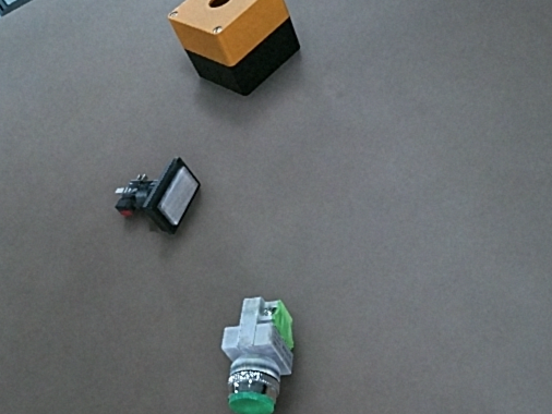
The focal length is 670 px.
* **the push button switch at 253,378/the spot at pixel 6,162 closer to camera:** The push button switch at 253,378
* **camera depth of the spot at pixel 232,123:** 0.57 m
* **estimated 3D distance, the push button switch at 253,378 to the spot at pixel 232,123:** 0.27 m
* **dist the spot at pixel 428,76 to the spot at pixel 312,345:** 0.24 m
